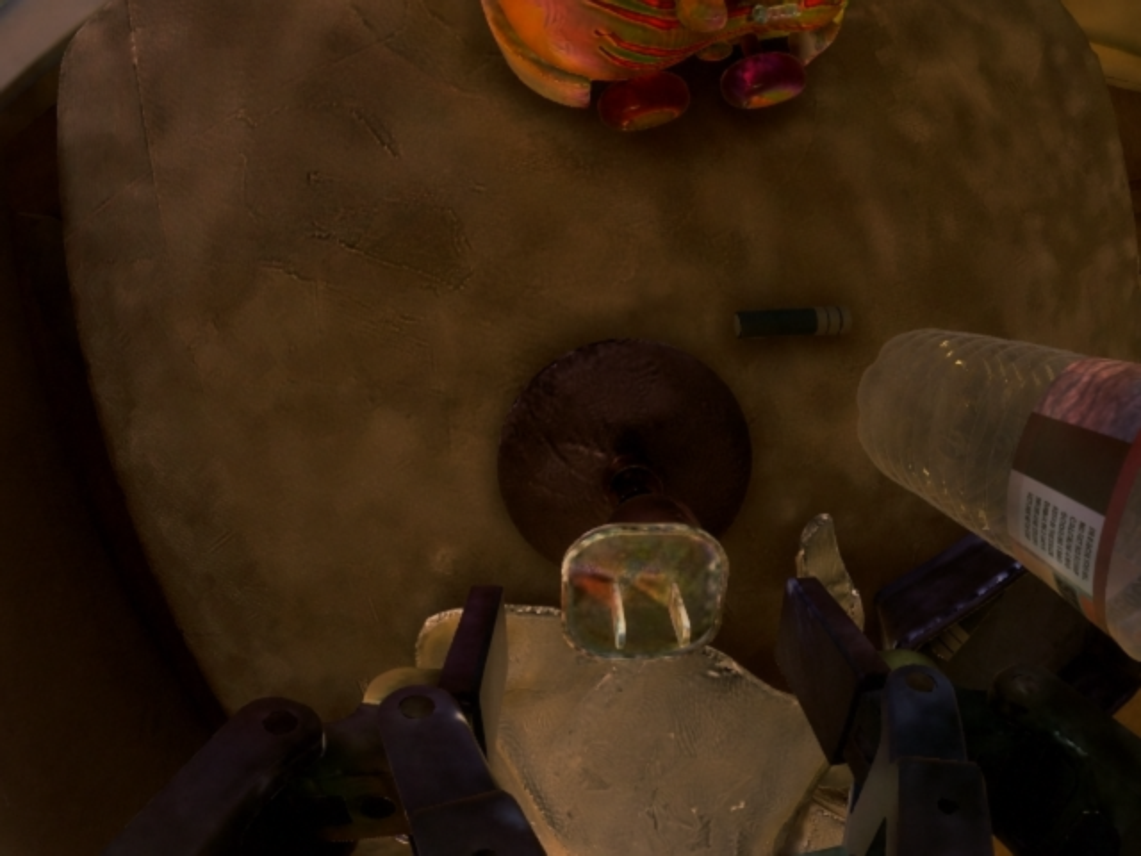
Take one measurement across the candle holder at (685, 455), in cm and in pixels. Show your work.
Physical size ≈ 9.2 cm
Edge pixels: (497, 468), (747, 426)
Size in the image = √((747 - 497)² + (468 - 426)²) = 254 px
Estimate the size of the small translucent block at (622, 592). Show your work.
Physical size ≈ 3.6 cm
Edge pixels: (562, 592), (725, 592)
Size in the image = 725 - 562 = 163 px
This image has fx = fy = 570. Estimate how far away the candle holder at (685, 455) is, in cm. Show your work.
Depth = focal length × physical size / size in the image = 570 × 9.2 / 254 = 20.6 cm
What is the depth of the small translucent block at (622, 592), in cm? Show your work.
Depth = focal length × physical size / size in the image = 570 × 3.6 / 163 = 12.6 cm
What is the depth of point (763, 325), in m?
0.19
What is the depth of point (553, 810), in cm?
19.9
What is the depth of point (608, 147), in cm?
18.3
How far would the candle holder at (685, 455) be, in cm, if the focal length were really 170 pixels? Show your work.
Depth = focal length × physical size / size in the image = 170 × 9.2 / 254 = 6.2 cm
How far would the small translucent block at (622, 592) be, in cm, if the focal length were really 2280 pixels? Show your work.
Depth = focal length × physical size / size in the image = 2280 × 3.6 / 163 = 50.4 cm
